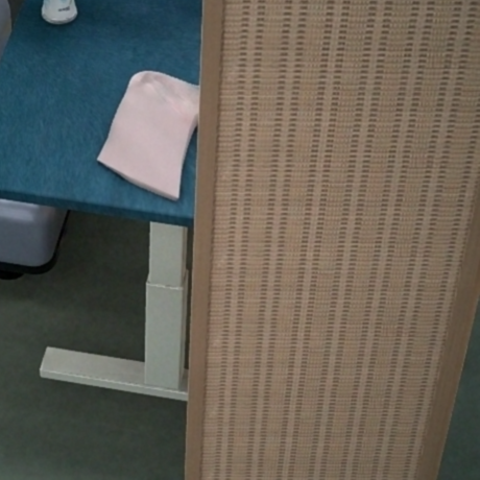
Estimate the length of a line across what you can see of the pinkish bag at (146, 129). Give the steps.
Physical size: about 15.5 cm
Edge pixels: (113, 118), (188, 144)
Size in the image = sqrt((188 - 113)^2 + (144 - 118)^2) = 79 px
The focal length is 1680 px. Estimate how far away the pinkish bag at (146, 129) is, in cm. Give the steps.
Depth = focal length * physical size / size in the image = 1680 * 15.5 / 79 = 329.6 cm
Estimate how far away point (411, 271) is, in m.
2.929
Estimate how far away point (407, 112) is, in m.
2.653
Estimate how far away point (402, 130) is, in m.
2.683
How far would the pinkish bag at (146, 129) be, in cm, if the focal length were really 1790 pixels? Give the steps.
Depth = focal length * physical size / size in the image = 1790 * 15.5 / 79 = 351.2 cm
